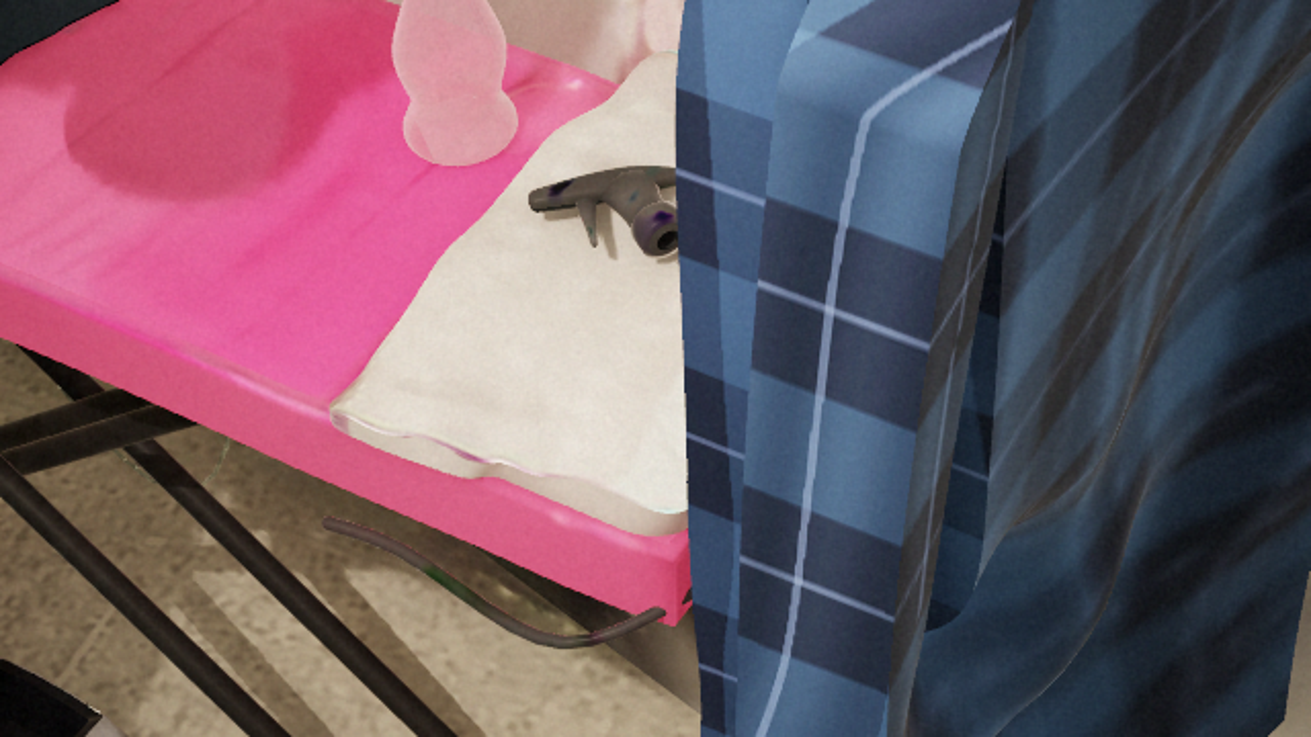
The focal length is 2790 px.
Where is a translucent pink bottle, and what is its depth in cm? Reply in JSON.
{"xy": [463, 95], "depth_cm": 160.7}
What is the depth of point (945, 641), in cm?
123.7
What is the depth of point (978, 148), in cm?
82.3
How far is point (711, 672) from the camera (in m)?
1.103
